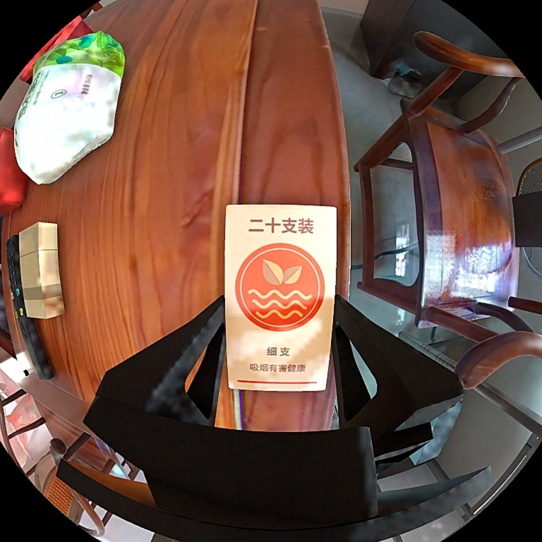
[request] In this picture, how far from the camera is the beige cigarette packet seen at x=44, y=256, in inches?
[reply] Approximately 4.8 inches.
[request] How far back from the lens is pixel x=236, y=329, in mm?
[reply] Approximately 109 millimetres.
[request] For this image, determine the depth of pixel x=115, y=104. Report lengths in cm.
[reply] Approximately 12.3 centimetres.
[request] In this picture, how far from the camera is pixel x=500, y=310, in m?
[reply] Approximately 0.310 metres.
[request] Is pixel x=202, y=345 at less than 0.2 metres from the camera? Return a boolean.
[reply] True
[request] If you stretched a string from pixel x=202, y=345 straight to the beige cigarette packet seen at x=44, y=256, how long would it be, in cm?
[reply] Approximately 18.9 centimetres.
